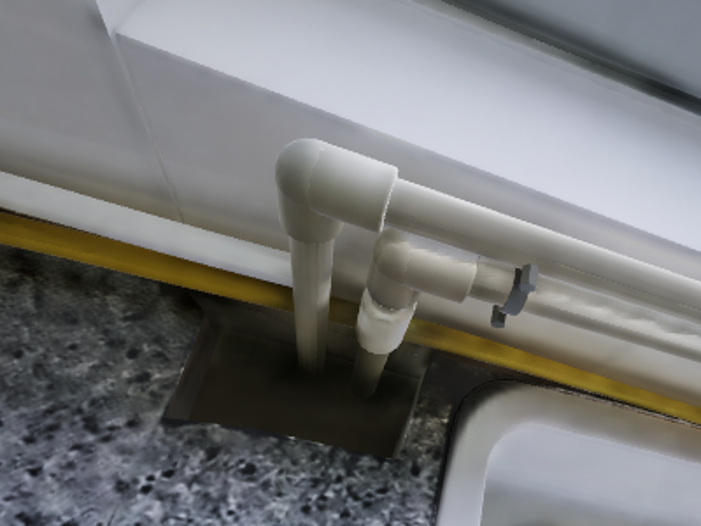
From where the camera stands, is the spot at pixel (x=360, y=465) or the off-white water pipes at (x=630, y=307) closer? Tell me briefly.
The off-white water pipes at (x=630, y=307) is nearer.
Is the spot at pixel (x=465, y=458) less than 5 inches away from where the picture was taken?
no
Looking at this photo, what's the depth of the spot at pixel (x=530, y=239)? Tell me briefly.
8 inches.
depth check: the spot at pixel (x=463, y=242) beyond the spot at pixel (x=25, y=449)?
no
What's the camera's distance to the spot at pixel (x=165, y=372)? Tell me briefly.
13 inches or so.
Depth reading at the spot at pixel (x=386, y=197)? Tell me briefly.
Around 8 inches.
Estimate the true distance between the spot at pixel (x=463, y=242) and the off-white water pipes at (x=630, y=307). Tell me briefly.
Approximately 4 inches.
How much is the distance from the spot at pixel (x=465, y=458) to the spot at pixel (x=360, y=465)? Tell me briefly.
Around 3 inches.
